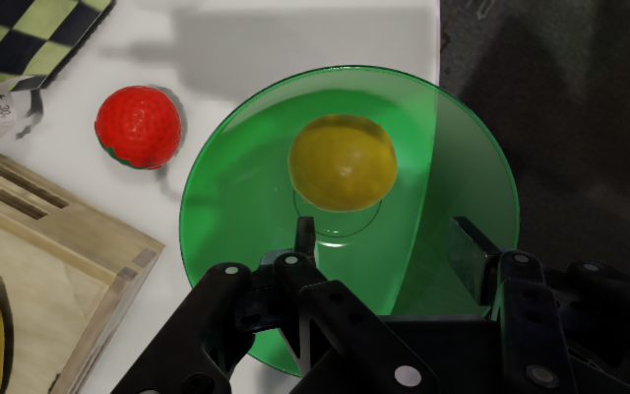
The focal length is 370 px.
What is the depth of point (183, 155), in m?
0.239
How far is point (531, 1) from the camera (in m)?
0.892
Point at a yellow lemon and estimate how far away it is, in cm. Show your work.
Location: (334, 175)
Edges: (288, 163), (397, 163)
Size in pixels = 397 - 288 = 109 px
True size: about 5.8 cm
Distance from the camera = focal length * true size / size in pixels = 370 * 5.8 / 109 = 19.7 cm
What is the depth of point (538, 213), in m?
1.037
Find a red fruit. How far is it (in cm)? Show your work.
Location: (146, 116)
Edges: (111, 156), (169, 98)
Size in pixels = sqrt((169 - 111)^2 + (156 - 98)^2) = 82 px
True size: about 4.5 cm
Distance from the camera = focal length * true size / size in pixels = 370 * 4.5 / 82 = 20.3 cm
